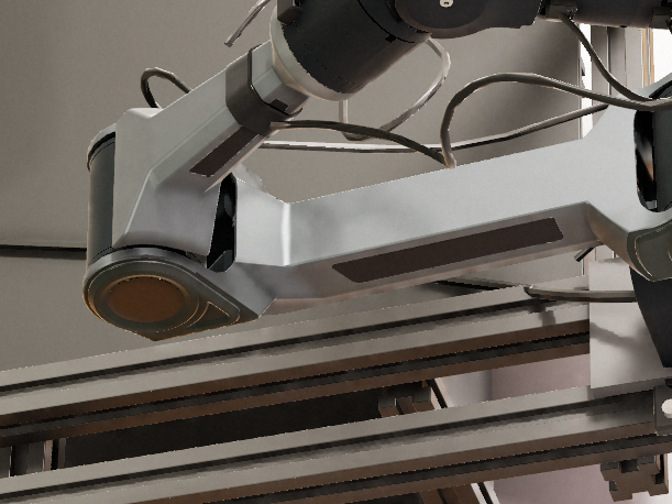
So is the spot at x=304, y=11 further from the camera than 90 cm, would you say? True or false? true
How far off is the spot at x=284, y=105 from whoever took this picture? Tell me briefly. The camera depth at the spot at x=284, y=105 is 209 cm.
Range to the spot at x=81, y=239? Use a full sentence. In camera coordinates, the spot at x=81, y=239 has a depth of 246 cm.
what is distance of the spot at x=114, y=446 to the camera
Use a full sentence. Looking through the camera, the spot at x=114, y=446 is about 270 cm away.
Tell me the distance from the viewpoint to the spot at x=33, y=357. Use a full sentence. The distance between the lens and the spot at x=33, y=357 is 242 cm.
